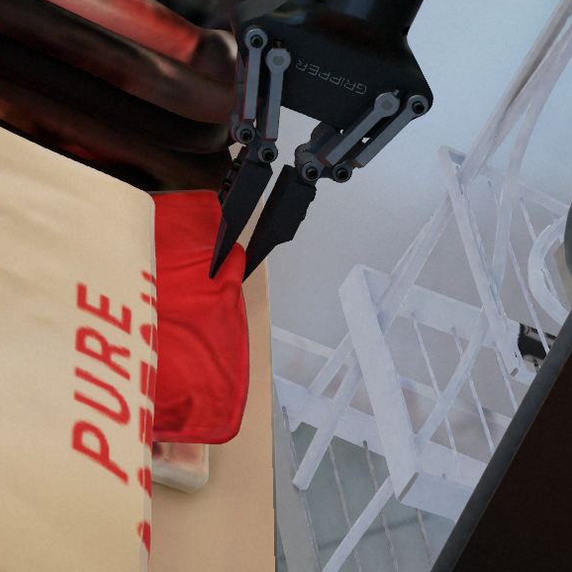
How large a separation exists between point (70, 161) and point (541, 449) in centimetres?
41.5

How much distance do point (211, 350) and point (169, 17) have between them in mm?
174

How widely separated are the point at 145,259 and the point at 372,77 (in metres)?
0.197

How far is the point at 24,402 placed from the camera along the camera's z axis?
3.127 feet

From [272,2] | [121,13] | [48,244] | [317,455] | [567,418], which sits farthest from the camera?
[317,455]

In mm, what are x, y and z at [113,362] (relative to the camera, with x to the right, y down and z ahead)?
(-61, 27, 1000)

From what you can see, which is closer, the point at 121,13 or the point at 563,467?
the point at 121,13

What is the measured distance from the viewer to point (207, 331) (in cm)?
124.2

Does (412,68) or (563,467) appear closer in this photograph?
(412,68)

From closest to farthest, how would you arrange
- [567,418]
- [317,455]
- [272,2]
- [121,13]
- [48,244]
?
[48,244]
[272,2]
[121,13]
[567,418]
[317,455]

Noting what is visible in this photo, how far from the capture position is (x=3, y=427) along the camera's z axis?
3.073ft

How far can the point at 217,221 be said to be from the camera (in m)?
1.332

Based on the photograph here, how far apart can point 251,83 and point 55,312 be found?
0.237 m

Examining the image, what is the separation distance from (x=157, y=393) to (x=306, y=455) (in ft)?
4.758

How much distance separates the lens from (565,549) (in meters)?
1.400

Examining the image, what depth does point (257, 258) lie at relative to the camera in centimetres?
125.7

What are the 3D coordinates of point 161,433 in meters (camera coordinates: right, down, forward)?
(-0.052, 0.062, 1.192)

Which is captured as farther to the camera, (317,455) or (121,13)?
(317,455)

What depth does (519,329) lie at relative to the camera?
2.783 metres

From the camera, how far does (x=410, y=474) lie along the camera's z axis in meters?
2.469

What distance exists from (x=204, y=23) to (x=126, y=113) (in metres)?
0.066

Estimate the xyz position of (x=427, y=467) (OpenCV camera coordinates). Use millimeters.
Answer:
(142, 182, 2863)

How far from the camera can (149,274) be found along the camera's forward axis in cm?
106.1
